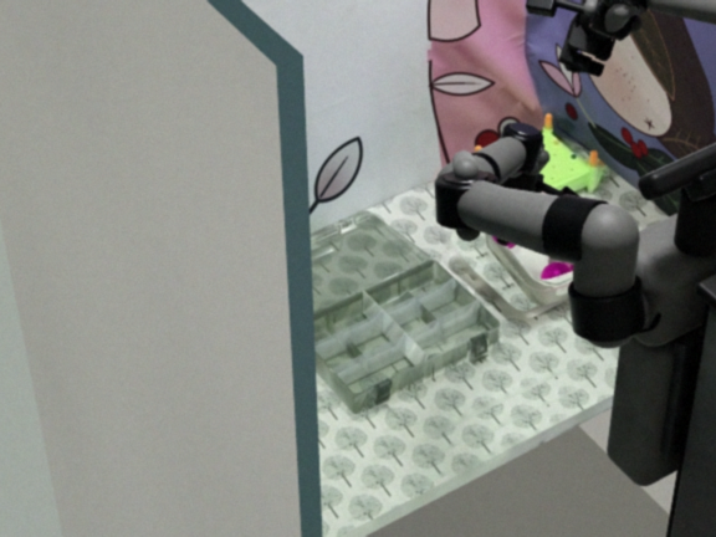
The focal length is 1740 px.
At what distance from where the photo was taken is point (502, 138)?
2619 millimetres

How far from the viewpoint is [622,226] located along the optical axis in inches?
85.89

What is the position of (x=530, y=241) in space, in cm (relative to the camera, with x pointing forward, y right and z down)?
(226.2, 22.4, -3.5)

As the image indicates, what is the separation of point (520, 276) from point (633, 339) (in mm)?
559

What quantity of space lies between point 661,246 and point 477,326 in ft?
2.077

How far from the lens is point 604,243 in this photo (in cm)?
217.9

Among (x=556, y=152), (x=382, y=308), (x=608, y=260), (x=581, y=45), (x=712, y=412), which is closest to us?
(x=608, y=260)

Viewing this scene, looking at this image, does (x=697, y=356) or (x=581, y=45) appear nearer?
(x=697, y=356)

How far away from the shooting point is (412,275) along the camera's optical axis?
2.929 metres

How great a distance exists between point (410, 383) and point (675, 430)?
0.499 meters

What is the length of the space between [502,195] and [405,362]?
0.580 meters

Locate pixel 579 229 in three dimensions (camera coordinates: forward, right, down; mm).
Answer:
(2195, 281, -50)

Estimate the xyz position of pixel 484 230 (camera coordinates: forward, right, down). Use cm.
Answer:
(234.3, 17.0, -5.1)

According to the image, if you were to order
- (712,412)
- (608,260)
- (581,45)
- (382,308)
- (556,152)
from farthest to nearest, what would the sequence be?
1. (556,152)
2. (382,308)
3. (581,45)
4. (712,412)
5. (608,260)

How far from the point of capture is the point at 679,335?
91.94 inches

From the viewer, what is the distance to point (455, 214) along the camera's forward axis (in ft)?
7.812

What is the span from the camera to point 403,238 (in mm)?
3004

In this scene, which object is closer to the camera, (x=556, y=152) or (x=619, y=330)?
(x=619, y=330)

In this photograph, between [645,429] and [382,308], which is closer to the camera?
[645,429]

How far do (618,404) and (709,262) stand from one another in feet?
0.942

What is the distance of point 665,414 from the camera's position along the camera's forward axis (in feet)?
7.937

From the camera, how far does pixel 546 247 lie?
7.347 ft

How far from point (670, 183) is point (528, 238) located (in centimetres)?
19.8
